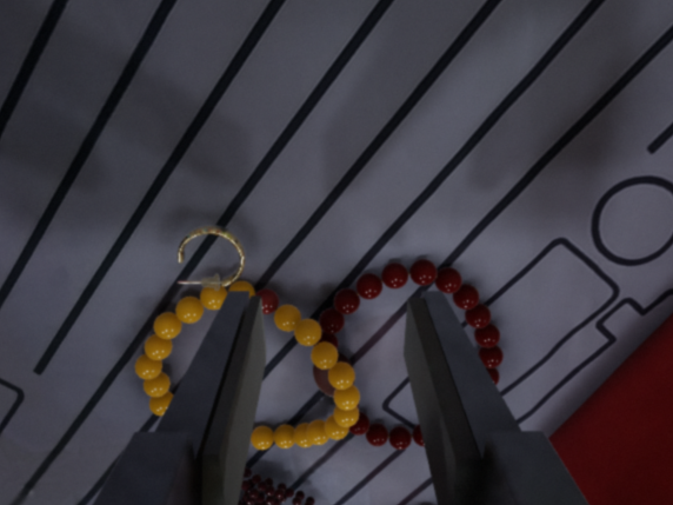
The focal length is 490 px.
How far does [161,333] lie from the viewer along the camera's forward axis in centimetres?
13.5

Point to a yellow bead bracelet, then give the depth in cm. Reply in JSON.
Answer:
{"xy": [345, 387], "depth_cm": 13.5}

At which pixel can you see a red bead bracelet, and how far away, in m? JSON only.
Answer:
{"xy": [342, 306], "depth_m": 0.138}

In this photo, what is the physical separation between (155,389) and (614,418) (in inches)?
5.45

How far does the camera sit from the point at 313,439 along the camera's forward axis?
150 millimetres

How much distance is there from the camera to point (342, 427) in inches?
5.74

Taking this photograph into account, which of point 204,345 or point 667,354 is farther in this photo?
point 667,354

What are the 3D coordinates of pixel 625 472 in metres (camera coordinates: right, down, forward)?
(0.081, 0.062, 0.136)

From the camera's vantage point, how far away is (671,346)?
144mm

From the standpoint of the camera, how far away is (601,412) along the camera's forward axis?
0.504 feet

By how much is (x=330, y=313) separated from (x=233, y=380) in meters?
0.071

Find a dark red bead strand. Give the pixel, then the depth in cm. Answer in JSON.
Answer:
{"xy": [253, 494], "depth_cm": 16.0}

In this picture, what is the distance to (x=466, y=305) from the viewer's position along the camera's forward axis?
13.9cm

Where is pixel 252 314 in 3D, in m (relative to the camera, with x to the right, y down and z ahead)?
(-0.015, 0.012, 0.089)

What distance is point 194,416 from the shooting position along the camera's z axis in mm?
65

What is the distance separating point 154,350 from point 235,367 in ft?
0.238

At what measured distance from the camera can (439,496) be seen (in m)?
0.068

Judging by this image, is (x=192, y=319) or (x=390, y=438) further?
(x=390, y=438)

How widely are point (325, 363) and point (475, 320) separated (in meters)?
0.046

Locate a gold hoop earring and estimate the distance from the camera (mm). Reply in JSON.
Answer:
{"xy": [204, 228], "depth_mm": 127}

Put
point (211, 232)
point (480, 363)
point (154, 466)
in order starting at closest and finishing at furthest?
point (154, 466) → point (480, 363) → point (211, 232)
